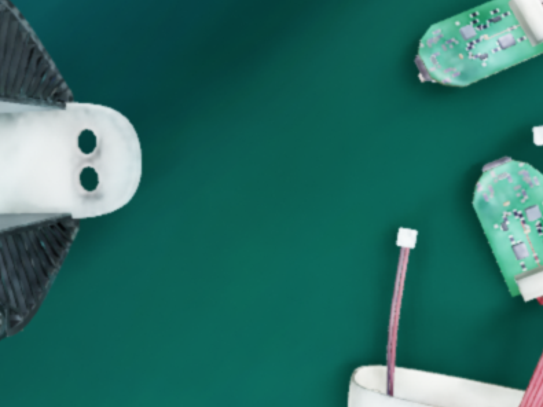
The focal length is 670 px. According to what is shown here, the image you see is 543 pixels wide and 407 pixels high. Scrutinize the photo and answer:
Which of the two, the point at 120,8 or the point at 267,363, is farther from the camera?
the point at 120,8

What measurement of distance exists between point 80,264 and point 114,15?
9.6cm

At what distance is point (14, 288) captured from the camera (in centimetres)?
15.4

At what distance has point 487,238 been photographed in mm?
212

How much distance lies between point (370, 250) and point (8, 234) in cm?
11.7

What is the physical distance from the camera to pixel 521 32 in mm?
208

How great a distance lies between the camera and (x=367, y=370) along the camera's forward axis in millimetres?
213

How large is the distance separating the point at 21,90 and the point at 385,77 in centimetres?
11.9

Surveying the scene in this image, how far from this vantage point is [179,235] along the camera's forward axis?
24.3 cm

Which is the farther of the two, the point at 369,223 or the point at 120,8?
the point at 120,8

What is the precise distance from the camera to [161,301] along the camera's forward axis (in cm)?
24.3

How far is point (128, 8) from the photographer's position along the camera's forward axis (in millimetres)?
253

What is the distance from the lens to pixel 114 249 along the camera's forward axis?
0.250 meters

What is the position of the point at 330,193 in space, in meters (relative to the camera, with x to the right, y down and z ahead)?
(0.020, -0.004, 0.227)

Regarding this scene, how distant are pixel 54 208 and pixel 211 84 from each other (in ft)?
0.266

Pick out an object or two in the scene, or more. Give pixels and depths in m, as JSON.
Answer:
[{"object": "green circuit board", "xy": [517, 198], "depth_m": 0.199}]

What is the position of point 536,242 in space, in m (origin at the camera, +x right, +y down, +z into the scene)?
(0.080, 0.012, 0.202)

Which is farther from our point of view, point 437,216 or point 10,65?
point 437,216
